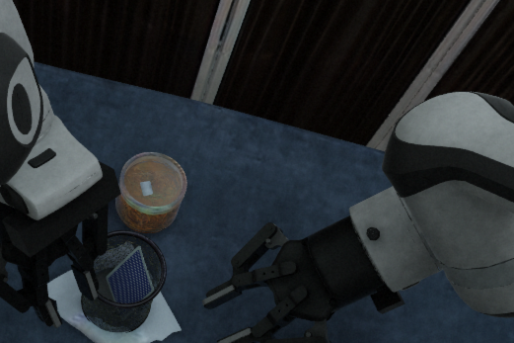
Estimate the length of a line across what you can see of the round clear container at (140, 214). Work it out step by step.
Physical size: about 7.3 cm
Opposite edges: (116, 211), (174, 219)
Size in pixels = sqrt((174 - 116)^2 + (219 - 211)^2) = 59 px
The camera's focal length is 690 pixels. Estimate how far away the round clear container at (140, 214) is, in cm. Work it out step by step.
Depth = focal length * physical size / size in pixels = 690 * 7.3 / 59 = 85.4 cm
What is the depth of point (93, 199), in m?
0.537
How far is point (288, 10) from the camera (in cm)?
111.8
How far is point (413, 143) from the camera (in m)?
0.495
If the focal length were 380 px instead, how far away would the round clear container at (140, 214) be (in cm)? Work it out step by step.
Depth = focal length * physical size / size in pixels = 380 * 7.3 / 59 = 47.0 cm
